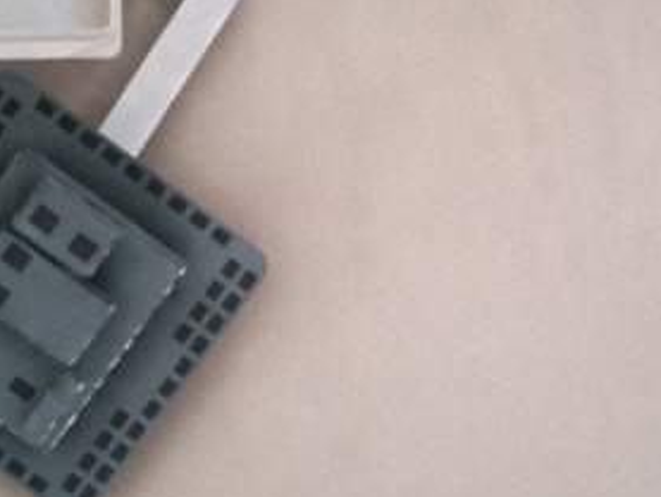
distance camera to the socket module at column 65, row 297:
0.430 metres
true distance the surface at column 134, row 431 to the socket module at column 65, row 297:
0.043 metres
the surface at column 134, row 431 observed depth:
0.453 metres
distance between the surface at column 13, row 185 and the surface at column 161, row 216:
0.037 metres
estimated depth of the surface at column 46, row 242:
0.429 metres
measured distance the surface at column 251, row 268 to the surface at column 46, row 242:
0.052 metres
